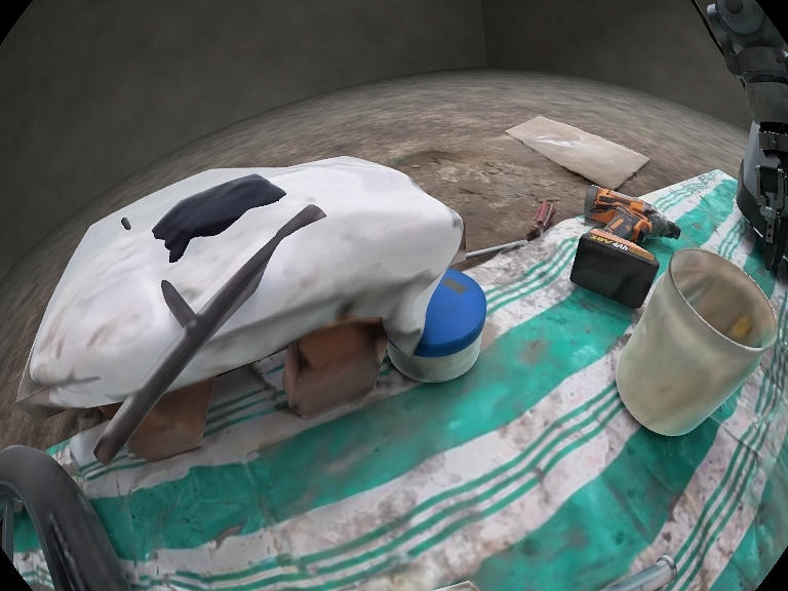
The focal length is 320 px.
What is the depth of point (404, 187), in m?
0.203
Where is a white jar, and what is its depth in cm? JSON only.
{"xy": [433, 365], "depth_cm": 26.7}
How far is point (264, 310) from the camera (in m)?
0.149
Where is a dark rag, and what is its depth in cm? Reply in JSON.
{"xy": [202, 212], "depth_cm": 21.6}
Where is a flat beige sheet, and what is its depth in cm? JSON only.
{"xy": [576, 153], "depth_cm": 64.7}
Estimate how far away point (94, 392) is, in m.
0.132
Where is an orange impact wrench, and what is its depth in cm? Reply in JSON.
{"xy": [616, 260], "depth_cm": 29.4}
